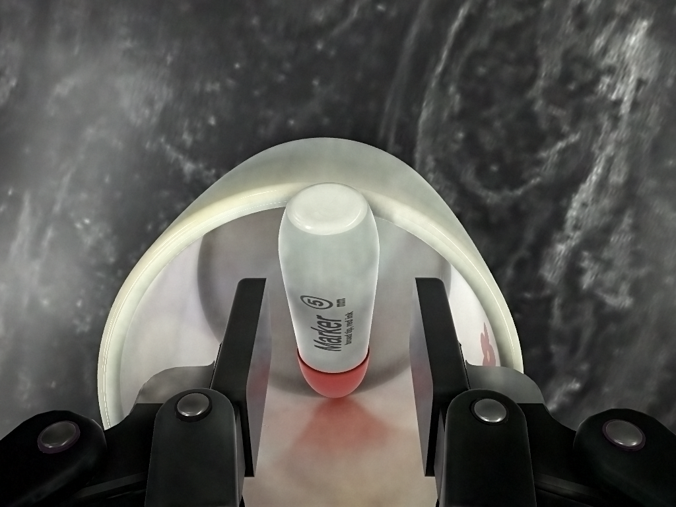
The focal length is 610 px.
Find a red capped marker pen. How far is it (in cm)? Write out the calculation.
Pixel: (343, 276)
Edges: (282, 277), (377, 277)
Span in the image = 377 − 282 = 95 px
True span ≈ 2.0 cm
Distance = focal length × true span / span in the image = 610 × 2.0 / 95 = 12.8 cm
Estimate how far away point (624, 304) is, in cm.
23.0
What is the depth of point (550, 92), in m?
0.213
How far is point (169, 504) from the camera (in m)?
0.078
